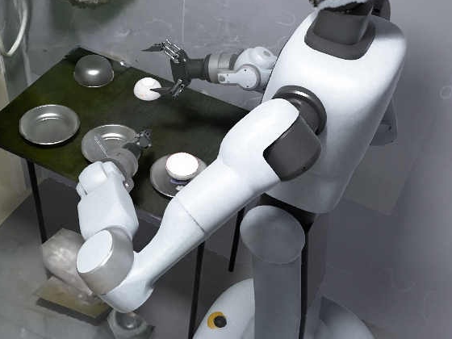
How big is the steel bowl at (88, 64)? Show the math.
Actual span ≈ 11.9 cm
Edges: (74, 71), (113, 71)
Span in pixels = 113 - 74 = 39 px
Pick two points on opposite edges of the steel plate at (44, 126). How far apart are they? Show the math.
Actual span ≈ 16.6 cm
Edges: (18, 124), (79, 124)
Span in pixels = 79 - 18 = 61 px
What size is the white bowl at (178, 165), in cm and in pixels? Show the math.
Actual span ≈ 8.5 cm
Edges: (166, 166), (198, 166)
Span in pixels = 198 - 166 = 32 px
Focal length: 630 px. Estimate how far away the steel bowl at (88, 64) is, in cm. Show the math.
Distance = focal length · actual span / span in pixels = 630 · 11.9 / 39 = 192.2 cm
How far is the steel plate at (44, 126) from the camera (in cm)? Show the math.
Distance = focal length · actual span / span in pixels = 630 · 16.6 / 61 = 171.4 cm
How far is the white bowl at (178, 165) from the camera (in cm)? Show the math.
Distance = focal length · actual span / span in pixels = 630 · 8.5 / 32 = 167.3 cm
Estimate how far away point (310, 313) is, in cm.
161.4
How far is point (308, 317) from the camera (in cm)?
160.9
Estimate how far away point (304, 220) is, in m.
1.38
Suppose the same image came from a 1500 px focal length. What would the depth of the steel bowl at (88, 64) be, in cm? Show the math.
Distance = focal length · actual span / span in pixels = 1500 · 11.9 / 39 = 457.7 cm
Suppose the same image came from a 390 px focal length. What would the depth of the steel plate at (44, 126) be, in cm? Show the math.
Distance = focal length · actual span / span in pixels = 390 · 16.6 / 61 = 106.1 cm
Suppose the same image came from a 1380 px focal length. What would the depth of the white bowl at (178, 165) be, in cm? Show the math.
Distance = focal length · actual span / span in pixels = 1380 · 8.5 / 32 = 366.6 cm
